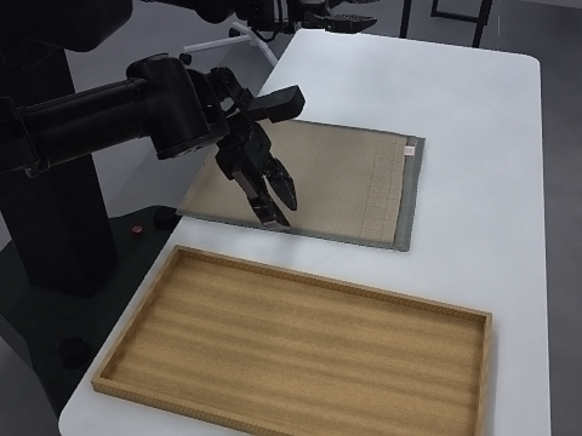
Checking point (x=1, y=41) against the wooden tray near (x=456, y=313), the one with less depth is the wooden tray near (x=456, y=313).
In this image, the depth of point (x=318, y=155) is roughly 1.21 m.
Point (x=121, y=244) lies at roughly 1.71 m from the camera.
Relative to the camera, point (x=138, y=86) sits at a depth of 0.78 m.
